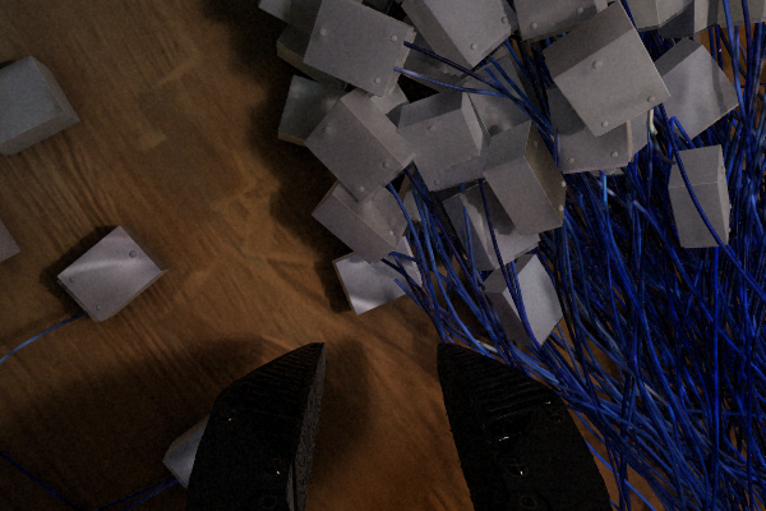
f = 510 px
Looking through the camera, the block seen at <373, 148> is about 18.0 cm away.
Looking through the camera, point <273, 242> is about 22.9 cm away.
Looking through the camera, point <697, 364> is about 22.7 cm away.
Looking through the camera, point <604, 127> is about 17.0 cm away.
Pointing the fingers straight at the block seen at <373, 148> calls for a shift of 0.3 cm to the left and 7.4 cm up.
To grasp point <604, 127>, the jaws have to slide right.
With respect to the fingers, point <697, 364> is located on the right.
